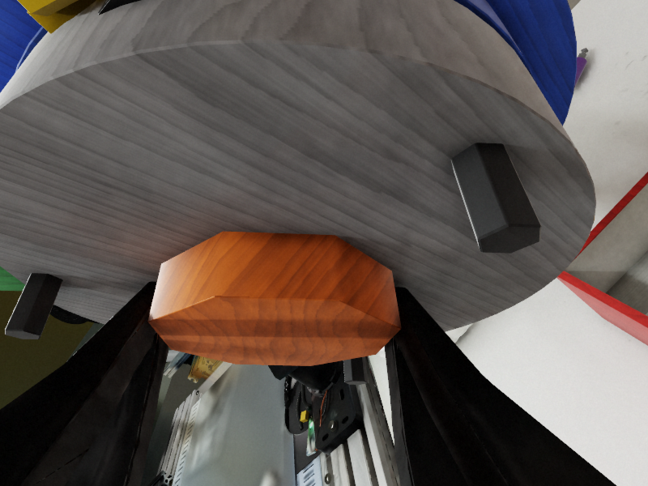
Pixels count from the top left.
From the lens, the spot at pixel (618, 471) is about two hundred eighty millimetres away.
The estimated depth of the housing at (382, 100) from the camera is fifty millimetres.
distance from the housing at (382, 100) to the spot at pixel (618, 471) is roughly three hundred thirty-two millimetres
